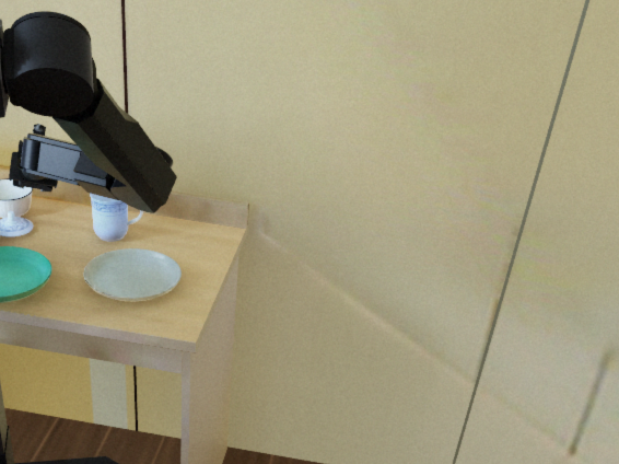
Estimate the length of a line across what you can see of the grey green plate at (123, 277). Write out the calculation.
Real span: about 20.0 cm
Opposite edges: (83, 274), (181, 274)
Span in the image = 181 - 83 = 98 px
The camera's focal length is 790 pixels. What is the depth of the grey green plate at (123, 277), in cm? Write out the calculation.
Depth = focal length * real span / span in the image = 790 * 20.0 / 98 = 161.2 cm
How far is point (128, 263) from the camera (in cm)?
170.8
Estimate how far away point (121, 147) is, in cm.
136.0
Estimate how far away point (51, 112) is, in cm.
123.3
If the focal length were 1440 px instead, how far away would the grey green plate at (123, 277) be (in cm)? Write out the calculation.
Depth = focal length * real span / span in the image = 1440 * 20.0 / 98 = 293.9 cm
